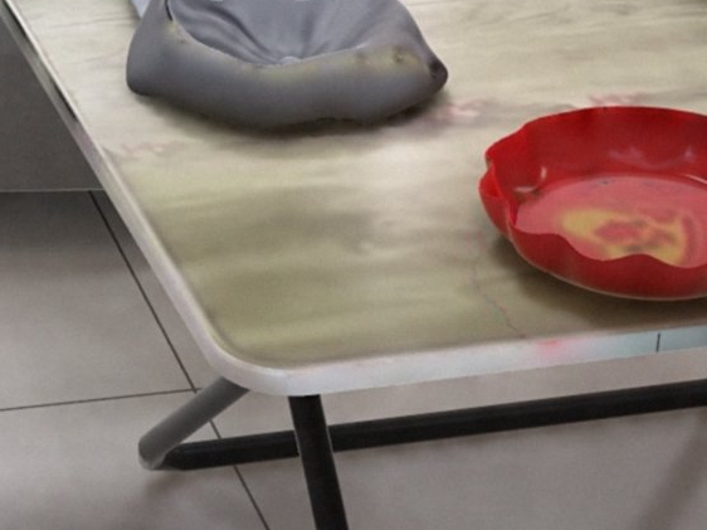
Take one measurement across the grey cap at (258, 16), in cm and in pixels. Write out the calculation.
True size ≈ 17.2 cm
Edge pixels: (138, 16), (412, 16)
Size in pixels = 412 - 138 = 274 px
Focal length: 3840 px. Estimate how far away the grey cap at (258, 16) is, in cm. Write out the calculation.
Distance from the camera = focal length × true size / size in pixels = 3840 × 17.2 / 274 = 241.1 cm
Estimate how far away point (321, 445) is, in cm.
253.7
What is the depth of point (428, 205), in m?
2.250
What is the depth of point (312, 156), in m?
2.302
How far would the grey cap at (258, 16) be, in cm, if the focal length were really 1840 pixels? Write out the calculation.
Distance from the camera = focal length × true size / size in pixels = 1840 × 17.2 / 274 = 115.5 cm
